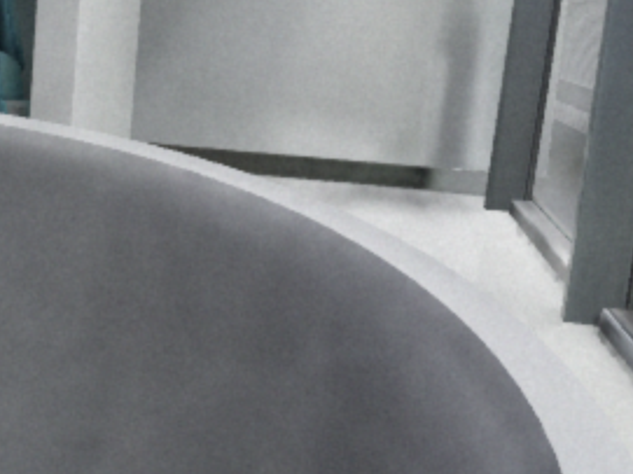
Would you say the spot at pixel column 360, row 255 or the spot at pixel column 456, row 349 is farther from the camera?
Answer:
spot at pixel column 360, row 255
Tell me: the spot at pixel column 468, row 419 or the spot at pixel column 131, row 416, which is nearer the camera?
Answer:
spot at pixel column 468, row 419
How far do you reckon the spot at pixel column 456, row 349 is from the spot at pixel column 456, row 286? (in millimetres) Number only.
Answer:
14
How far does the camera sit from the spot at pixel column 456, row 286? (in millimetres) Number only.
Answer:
149
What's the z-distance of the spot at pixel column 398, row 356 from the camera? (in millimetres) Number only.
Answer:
148
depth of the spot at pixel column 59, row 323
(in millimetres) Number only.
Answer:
201
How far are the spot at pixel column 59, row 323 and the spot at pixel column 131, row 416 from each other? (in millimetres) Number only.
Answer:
19
